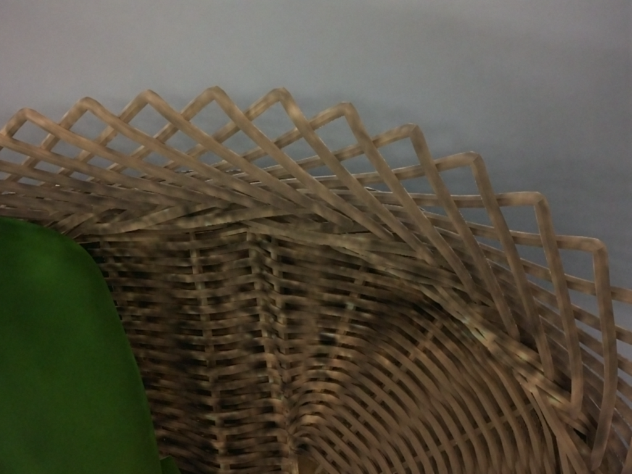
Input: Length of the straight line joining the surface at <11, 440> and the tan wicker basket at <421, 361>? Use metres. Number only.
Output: 0.109
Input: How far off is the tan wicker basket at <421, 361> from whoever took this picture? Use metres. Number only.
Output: 0.184
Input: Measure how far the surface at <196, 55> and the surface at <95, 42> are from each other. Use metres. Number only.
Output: 0.035
